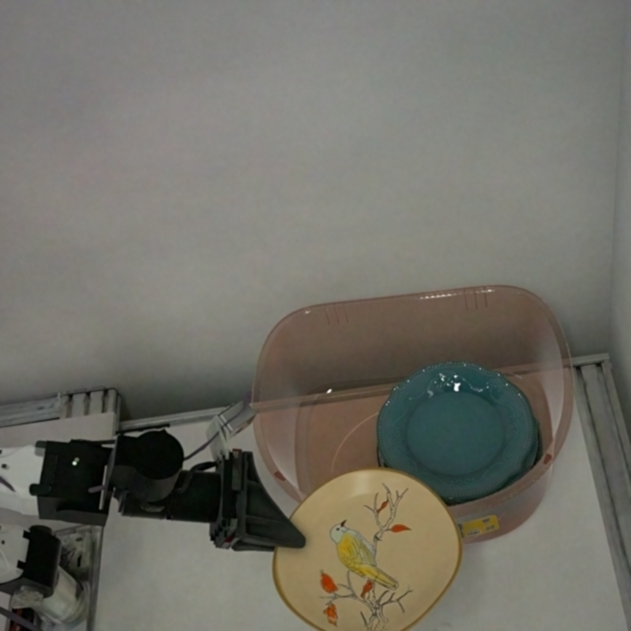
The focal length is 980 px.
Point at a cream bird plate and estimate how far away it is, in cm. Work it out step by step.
Position in the image: (362, 540)
Edges: (307, 624), (426, 485)
Span in the image = √((426 − 307)² + (624 − 485)²) = 183 px
True span ≈ 20.3 cm
Depth = focal length × true span / span in the image = 980 × 20.3 / 183 = 108.7 cm
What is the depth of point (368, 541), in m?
1.097
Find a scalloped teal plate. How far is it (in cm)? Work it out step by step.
Position in the image: (482, 436)
Edges: (391, 388), (522, 466)
Span in the image = √((522 − 391)² + (466 − 388)²) = 152 px
True span ≈ 21.3 cm
Depth = focal length × true span / span in the image = 980 × 21.3 / 152 = 137.3 cm
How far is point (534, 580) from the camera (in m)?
1.256
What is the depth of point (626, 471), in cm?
134.5
